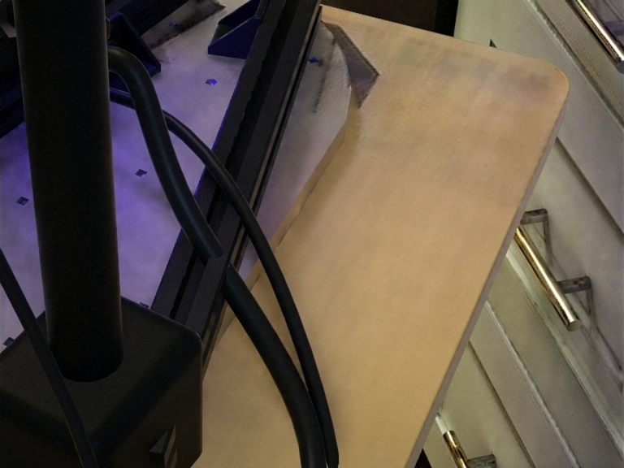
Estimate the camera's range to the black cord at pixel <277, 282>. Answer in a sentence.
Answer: The distance from the camera to the black cord at pixel <277, 282> comes out to 23.7 in.
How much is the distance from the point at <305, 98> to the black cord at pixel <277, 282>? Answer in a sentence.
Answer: The point at <305, 98> and the black cord at pixel <277, 282> sit about 6.0 in from each other.
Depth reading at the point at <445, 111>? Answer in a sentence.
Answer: The distance from the camera to the point at <445, 111> comes out to 29.3 in.
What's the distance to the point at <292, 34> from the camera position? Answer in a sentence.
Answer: From the lens, the point at <292, 34> is about 28.5 in away.
